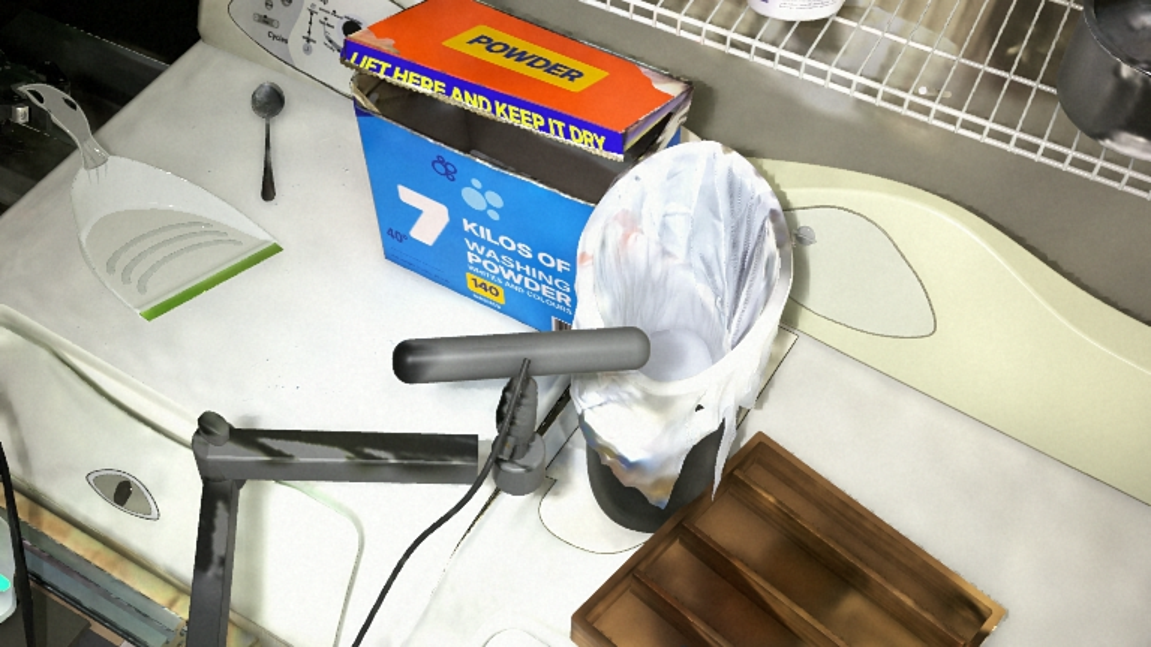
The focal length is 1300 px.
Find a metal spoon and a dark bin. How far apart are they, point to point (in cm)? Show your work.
Metal spoon: at (264, 104), depth ≈ 160.6 cm
Dark bin: at (681, 249), depth ≈ 127.7 cm
Gap across the image ≈ 52.7 cm
Depth gap = 160.6 − 127.7 = 32.9 cm
Total distance = √(gap across the image² + depth gap²) = √(52.7² + 32.9²) = 62.1 cm
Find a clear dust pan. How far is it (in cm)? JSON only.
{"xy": [158, 243], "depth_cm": 138.7}
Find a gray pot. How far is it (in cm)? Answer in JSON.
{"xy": [1094, 102], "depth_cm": 114.8}
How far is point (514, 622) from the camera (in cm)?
123.9
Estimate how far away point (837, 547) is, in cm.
121.0
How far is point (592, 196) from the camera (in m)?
1.444
